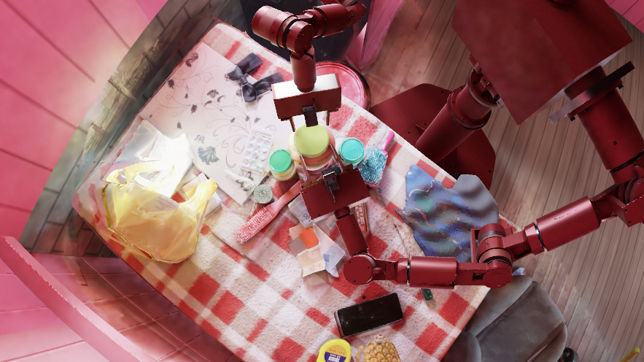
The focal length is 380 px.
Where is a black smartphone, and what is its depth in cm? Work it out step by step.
Pixel: (385, 312)
Edges: (339, 323), (400, 305)
Apparent size = √((400 - 339)² + (323 - 305)²) = 64 px
Actual size ≈ 16.2 cm
Depth = focal length · actual size / apparent size = 380 · 16.2 / 64 = 96.2 cm
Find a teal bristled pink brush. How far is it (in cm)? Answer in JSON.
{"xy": [373, 179], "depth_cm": 95.4}
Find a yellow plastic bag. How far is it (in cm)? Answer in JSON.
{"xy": [126, 205], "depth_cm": 90.7}
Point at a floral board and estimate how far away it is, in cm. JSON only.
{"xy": [203, 79], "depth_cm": 107.3}
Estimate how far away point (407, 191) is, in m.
0.975
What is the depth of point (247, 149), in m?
1.019
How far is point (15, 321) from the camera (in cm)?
59.6
